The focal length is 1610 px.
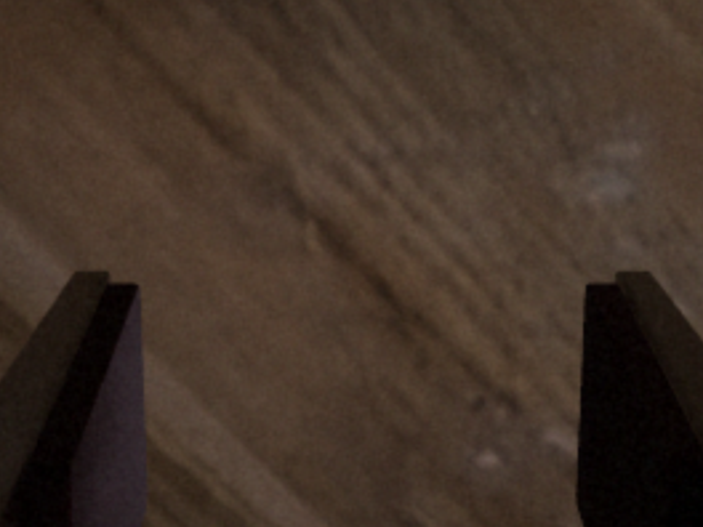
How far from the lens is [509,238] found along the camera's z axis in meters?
0.252

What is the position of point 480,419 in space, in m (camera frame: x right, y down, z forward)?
(0.022, 0.026, 0.271)

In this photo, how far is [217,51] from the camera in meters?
0.235

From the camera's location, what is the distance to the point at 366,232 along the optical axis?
252mm

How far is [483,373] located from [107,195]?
2.69 inches

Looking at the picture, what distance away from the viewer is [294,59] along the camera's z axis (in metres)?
0.236

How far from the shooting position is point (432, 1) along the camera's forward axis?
0.232 meters

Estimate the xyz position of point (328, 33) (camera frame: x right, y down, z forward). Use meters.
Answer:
(-0.003, -0.034, 0.234)

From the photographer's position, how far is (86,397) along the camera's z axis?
0.413 ft

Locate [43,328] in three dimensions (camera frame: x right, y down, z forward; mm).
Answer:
(-26, 6, 138)

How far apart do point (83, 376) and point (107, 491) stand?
0.40 inches

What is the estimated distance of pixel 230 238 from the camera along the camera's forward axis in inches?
9.92

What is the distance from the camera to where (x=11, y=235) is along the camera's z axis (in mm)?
251

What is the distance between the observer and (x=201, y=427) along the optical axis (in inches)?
10.68
